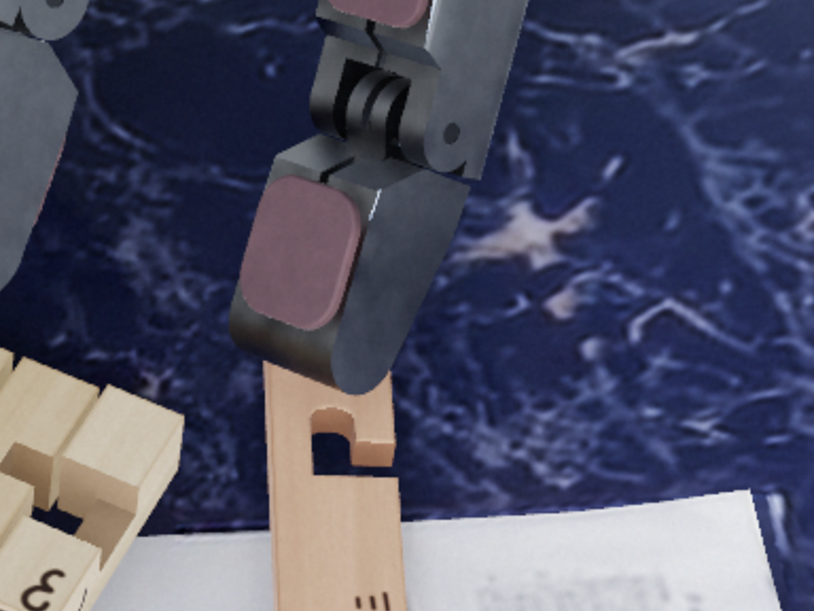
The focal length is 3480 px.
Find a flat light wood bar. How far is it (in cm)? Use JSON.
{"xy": [325, 537], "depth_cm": 76.2}
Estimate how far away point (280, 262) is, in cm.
76.4
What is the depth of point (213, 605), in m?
0.760
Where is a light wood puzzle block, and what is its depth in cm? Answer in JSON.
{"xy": [132, 463], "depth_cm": 75.7}
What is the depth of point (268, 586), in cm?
76.4
